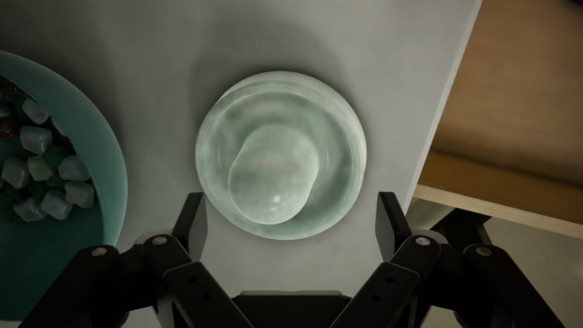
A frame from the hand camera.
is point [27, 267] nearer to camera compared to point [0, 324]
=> Yes.
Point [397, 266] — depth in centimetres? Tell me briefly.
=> The camera is separated from point [397, 266] by 13.0 cm.
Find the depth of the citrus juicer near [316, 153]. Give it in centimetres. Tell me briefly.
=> The estimated depth of the citrus juicer near [316, 153] from the camera is 25.3 cm.
